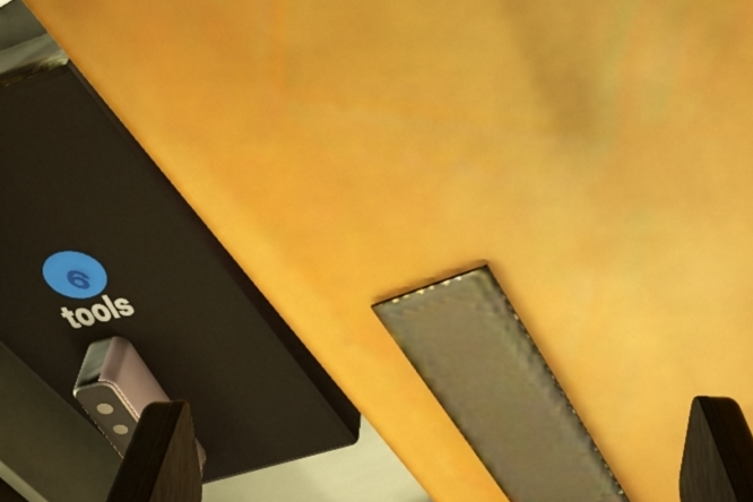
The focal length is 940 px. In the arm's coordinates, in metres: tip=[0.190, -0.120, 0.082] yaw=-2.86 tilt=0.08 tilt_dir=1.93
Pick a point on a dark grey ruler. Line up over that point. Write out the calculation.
Dark grey ruler: pixel (555, 448)
Going straight down, the gripper lands at: (437, 242)
Error right in the picture ≈ 0.029 m
Error up in the picture ≈ -0.059 m
Picture right, in the arm's axes = (cos(yaw), sin(yaw)) = (cos(-2.86), sin(-2.86)) = (-0.961, -0.278)
Picture up, in the arm's axes = (-sin(yaw), cos(yaw)) = (0.278, -0.961)
Move = error right × picture right + error up × picture up = 0.029 × (-0.961, -0.278) + (-0.059) × (0.278, -0.961) = (-0.044, 0.049) m
Target = tip + move = (0.190, -0.120) + (-0.044, 0.049) = (0.146, -0.071) m
Length of the move = √((-0.044)² + 0.049²) = 0.066 m
Lined up before moving (within 0.02 m)? 0.066 ≥ 0.02, so no
